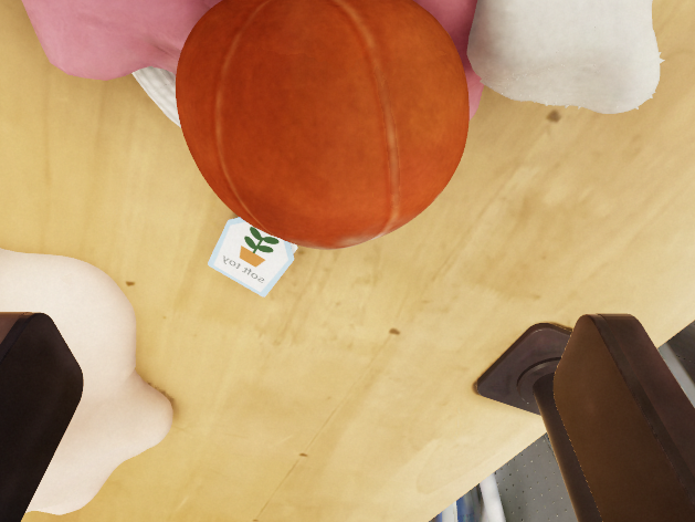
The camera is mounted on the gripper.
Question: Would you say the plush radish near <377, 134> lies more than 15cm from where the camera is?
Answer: no

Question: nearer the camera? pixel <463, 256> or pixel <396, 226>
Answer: I'd say pixel <396, 226>.

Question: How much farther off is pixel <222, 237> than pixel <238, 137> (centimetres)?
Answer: The gap is 10.8cm.

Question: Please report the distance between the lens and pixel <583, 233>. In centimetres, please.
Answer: About 22.1cm from the camera.

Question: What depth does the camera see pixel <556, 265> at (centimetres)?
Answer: It's roughly 23.4cm from the lens.

